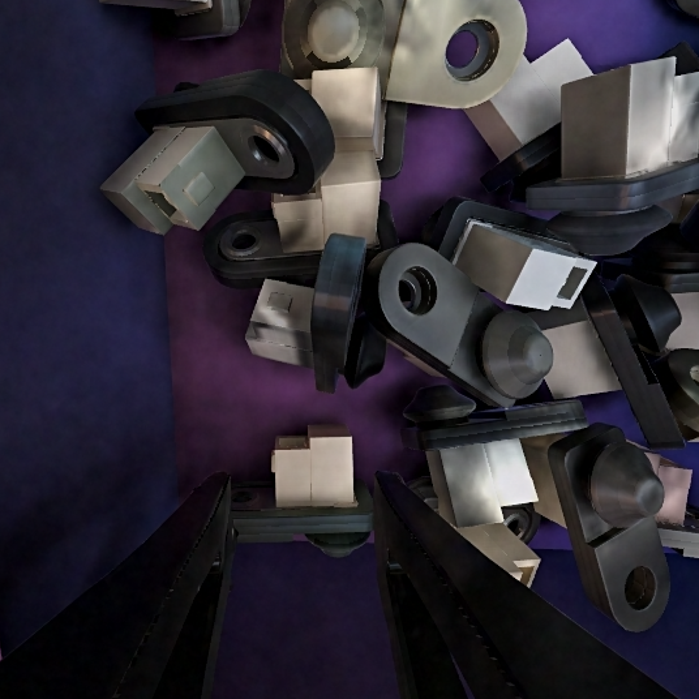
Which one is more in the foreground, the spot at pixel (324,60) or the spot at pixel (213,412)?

the spot at pixel (324,60)

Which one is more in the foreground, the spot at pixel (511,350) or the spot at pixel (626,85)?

the spot at pixel (626,85)

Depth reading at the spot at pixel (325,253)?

~6.2 cm

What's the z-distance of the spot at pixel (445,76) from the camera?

~7.1 cm

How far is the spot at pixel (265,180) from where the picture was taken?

~6.6 cm

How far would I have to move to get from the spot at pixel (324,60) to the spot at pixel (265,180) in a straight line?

~2.4 cm

